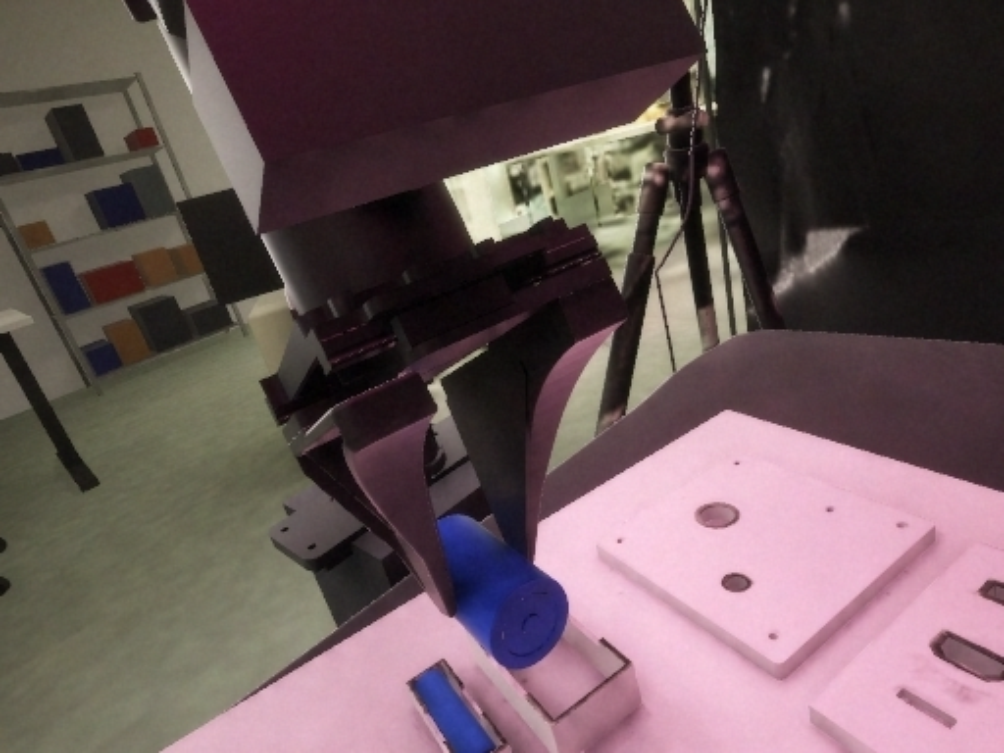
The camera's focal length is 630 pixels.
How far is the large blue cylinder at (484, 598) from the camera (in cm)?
21.0
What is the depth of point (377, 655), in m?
0.301
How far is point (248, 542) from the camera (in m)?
1.904
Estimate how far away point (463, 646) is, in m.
0.294
